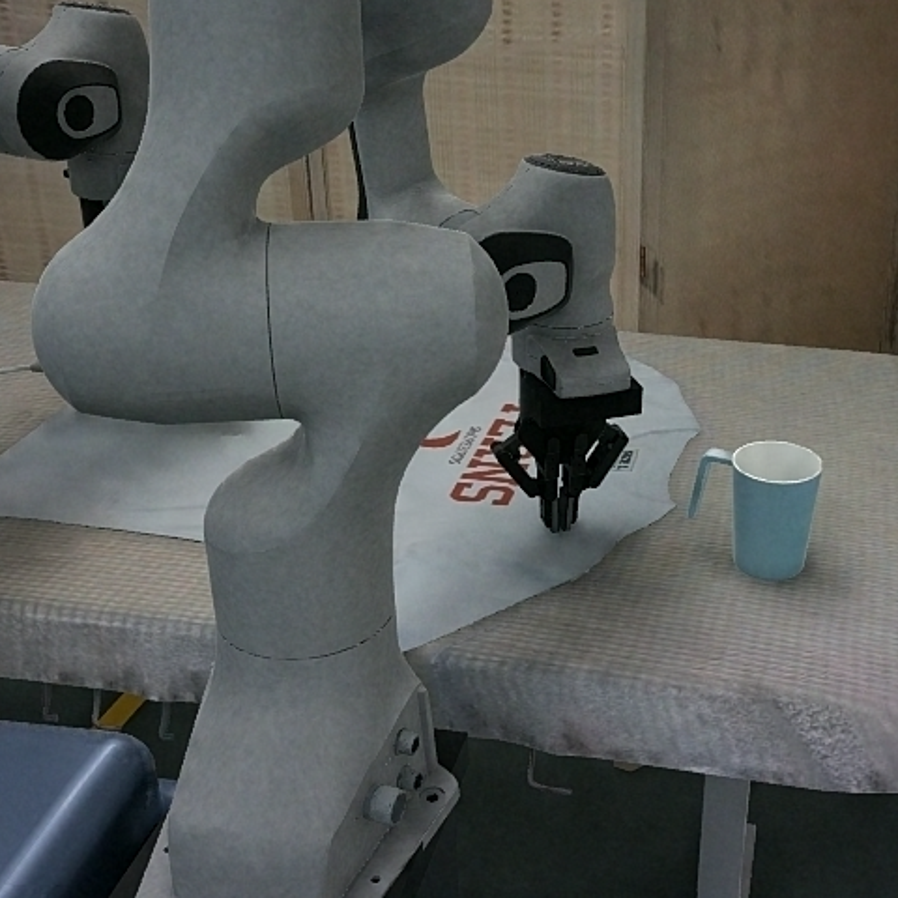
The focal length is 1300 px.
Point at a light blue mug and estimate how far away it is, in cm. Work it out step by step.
Pixel: (784, 526)
Edge pixels: (739, 570), (765, 441)
Apparent size = √((765 - 739)² + (570 - 441)²) = 132 px
True size ≈ 11.8 cm
Depth = focal length × true size / apparent size = 1300 × 11.8 / 132 = 116.2 cm
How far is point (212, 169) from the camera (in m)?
0.659
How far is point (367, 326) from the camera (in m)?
0.685
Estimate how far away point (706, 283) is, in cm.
175.7
